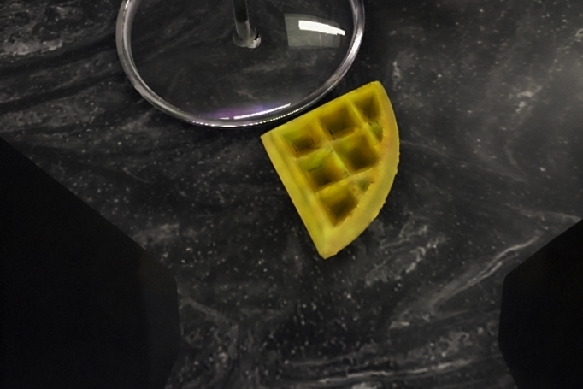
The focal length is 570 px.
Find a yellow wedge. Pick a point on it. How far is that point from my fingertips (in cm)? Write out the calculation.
Where the fingertips would meet: at (340, 307), depth ≈ 8.4 cm
Yellow wedge: at (344, 168), depth ≈ 31.2 cm
Ahead = object depth − fingertip depth = 31.2 − 8.4 = 22.8 cm
Right of the fingertips ≈ 0.7 cm
Down from the fingertips ≈ -0.7 cm
Distance = √(ahead² + right² + down²) = √(22.8² + 0.7² + (-0.7)²) = 22.8 cm
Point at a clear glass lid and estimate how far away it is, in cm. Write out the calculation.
Pixel: (231, 14)
Opposite edges: (117, 47), (364, 6)
Apparent span = √((364 − 117)² + (47 − 6)²) = 250 px
Actual span ≈ 16.8 cm
Depth = focal length × actual span / apparent span = 570 × 16.8 / 250 = 38.3 cm
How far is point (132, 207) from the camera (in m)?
0.341
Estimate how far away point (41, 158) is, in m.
0.356
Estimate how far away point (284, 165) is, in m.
0.318
